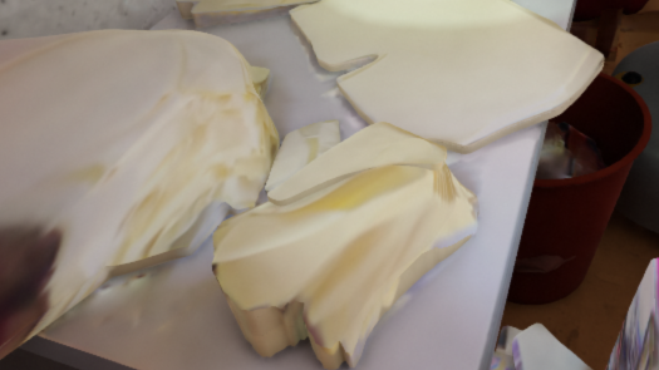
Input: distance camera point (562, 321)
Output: approx. 1.106 m
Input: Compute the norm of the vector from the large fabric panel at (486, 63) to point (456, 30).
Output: approx. 0.079 m
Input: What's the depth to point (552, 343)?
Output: approx. 0.499 m
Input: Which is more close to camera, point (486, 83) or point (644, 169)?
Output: point (486, 83)
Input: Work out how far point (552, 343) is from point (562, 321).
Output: approx. 0.676 m
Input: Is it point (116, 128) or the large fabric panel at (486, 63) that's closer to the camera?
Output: point (116, 128)
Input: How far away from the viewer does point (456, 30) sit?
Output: approx. 0.628 m
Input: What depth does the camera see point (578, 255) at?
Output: approx. 1.033 m
